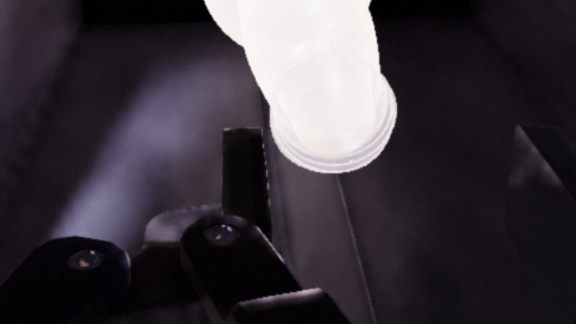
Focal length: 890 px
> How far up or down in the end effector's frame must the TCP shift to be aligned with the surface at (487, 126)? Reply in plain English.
The TCP, moving up or down in the tool frame to center on the surface at (487, 126), needs to go 51 mm down.
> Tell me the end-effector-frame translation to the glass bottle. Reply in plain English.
Your fingertips get to the glass bottle if you move the hand 13 mm left, 16 mm up and 58 mm forward.
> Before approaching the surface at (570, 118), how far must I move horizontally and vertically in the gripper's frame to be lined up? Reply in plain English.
Aligning the claw with the surface at (570, 118) in the gripper's own frame takes 92 mm right and 47 mm down.
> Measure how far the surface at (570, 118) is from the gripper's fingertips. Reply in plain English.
Distance from the fingertips to the surface at (570, 118): 173 mm.
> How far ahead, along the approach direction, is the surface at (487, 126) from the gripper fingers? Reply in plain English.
The approach depth from the fingertips to the surface at (487, 126) is about 139 mm.
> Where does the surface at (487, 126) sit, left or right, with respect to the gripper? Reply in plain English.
From the hand's current position, the surface at (487, 126) is to the right.
